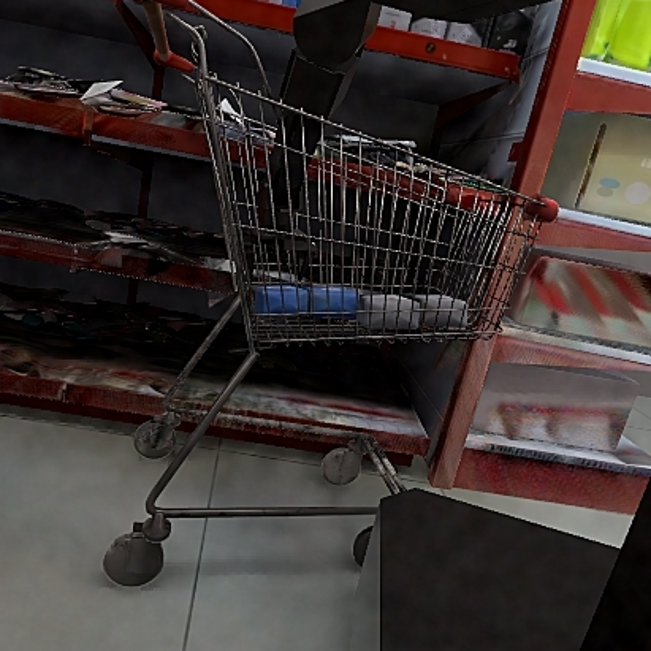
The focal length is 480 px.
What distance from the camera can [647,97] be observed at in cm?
111.0

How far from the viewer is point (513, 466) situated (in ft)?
4.536

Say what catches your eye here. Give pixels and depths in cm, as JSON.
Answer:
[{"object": "wire shopping cart", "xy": [141, 548], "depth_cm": 79.8}]

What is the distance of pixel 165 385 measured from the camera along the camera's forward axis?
4.068ft

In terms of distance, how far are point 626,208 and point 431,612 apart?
3.489 feet

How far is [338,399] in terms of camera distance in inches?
54.58

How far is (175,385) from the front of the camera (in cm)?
110.6

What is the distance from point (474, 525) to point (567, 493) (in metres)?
0.724

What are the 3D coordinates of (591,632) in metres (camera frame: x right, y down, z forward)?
(0.298, 0.348, 0.625)

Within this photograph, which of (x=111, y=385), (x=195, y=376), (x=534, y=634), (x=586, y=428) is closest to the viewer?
(x=534, y=634)

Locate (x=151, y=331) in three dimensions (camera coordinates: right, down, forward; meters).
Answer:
(-0.557, 0.018, 1.456)

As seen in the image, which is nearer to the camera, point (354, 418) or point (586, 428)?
point (354, 418)

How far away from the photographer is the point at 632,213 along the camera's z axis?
1248 mm

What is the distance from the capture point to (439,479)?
1.351 m

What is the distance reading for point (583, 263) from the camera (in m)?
1.236

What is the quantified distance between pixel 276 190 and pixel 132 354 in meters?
0.750

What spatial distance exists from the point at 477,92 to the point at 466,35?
0.612ft
